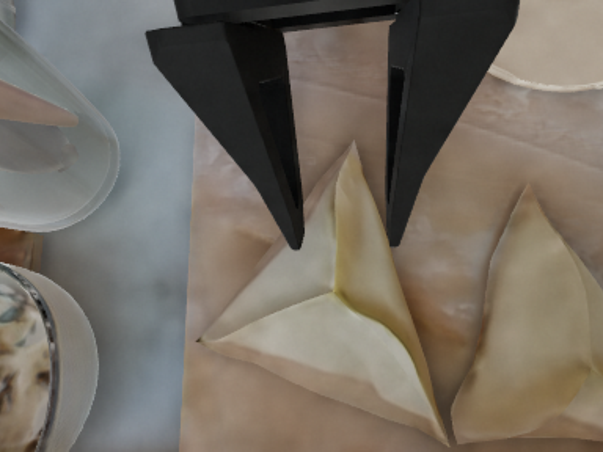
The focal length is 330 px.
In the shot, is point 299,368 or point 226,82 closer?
point 226,82

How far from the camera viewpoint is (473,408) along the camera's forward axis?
12.4 centimetres

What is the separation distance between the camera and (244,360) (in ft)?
0.494

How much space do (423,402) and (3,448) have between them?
197 millimetres

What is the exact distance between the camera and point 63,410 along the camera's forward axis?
0.453 feet

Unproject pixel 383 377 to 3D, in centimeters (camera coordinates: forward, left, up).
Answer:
(12.9, -3.3, -5.9)

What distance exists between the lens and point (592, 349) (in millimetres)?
111

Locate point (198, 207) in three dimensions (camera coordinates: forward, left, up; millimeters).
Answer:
(171, 51, 9)

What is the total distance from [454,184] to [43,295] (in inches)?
7.43

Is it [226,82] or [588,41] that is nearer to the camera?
[226,82]

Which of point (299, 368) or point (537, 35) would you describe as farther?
point (537, 35)

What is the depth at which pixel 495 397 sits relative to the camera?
4.78 inches

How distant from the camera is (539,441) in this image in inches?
5.07

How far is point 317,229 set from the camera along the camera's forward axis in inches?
5.76

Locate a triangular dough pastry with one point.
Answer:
(324, 333)

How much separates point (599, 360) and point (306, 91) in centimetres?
17.0

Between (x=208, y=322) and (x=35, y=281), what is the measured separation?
0.074m

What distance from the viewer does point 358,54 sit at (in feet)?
0.589
